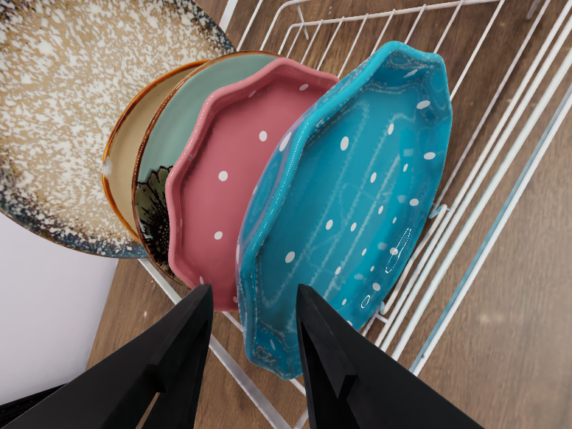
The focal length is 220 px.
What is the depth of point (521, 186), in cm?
9.9
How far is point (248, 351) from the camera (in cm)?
9.6
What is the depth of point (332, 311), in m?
0.070
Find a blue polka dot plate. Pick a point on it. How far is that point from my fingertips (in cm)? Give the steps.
Where the fingertips would meet: at (254, 297), depth ≈ 9.6 cm
Blue polka dot plate: at (337, 191), depth ≈ 12.1 cm
Forward = object depth - fingertip depth = 12.1 - 9.6 = 2.5 cm
Right of the fingertips ≈ 4.6 cm
Down from the fingertips ≈ -4.9 cm
Total distance = √(forward² + right² + down²) = √(2.5² + 4.6² + (-4.9)²) = 7.2 cm
